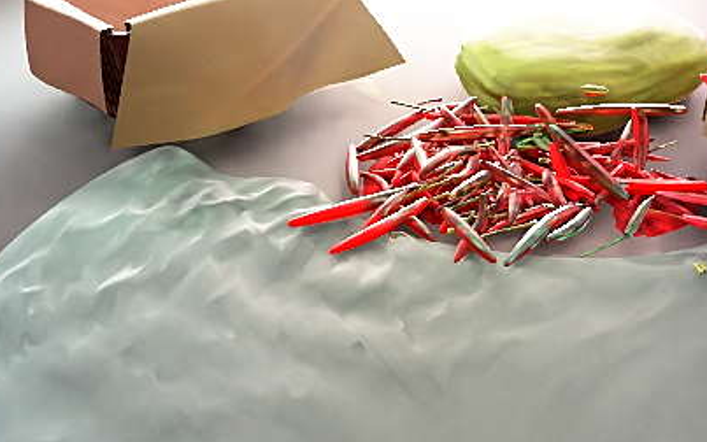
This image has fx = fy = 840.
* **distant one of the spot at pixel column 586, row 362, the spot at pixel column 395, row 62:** The spot at pixel column 395, row 62.
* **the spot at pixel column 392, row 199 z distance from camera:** 47.5in.
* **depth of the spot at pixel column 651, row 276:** 41.4in.
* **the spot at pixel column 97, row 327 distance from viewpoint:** 43.2in.
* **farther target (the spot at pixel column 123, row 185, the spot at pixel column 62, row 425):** The spot at pixel column 123, row 185.
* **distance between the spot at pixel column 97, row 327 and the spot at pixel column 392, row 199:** 16.5in.
